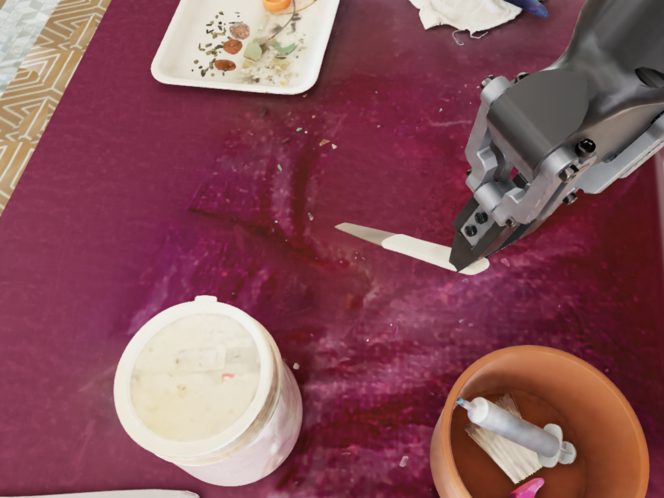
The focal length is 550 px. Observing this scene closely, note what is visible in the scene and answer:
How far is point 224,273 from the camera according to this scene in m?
0.498

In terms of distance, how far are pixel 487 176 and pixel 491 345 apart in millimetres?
273

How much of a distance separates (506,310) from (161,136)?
0.386 metres

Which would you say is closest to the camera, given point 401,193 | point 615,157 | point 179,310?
point 615,157

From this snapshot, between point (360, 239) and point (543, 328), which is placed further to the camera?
point (360, 239)

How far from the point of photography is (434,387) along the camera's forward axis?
0.438 m

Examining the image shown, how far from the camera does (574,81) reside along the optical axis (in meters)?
0.163

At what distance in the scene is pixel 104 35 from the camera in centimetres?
66.0

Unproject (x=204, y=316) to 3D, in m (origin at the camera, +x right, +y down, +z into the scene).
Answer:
(-0.083, 0.044, 0.357)

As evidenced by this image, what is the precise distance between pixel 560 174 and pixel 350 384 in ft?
1.002

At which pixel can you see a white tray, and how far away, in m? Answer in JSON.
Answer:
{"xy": [310, 35], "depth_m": 0.627}

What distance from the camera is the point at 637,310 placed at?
0.455 metres

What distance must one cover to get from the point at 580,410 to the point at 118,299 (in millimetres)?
386

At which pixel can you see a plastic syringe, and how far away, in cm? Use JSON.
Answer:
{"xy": [535, 441], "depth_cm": 36.8}

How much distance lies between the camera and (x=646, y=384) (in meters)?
0.428

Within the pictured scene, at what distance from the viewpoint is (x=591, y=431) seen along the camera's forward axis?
378mm

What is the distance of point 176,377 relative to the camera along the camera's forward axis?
337 mm

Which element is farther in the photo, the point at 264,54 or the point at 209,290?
the point at 264,54

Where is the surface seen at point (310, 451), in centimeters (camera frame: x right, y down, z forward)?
(-1.6, 15.5, 42.0)
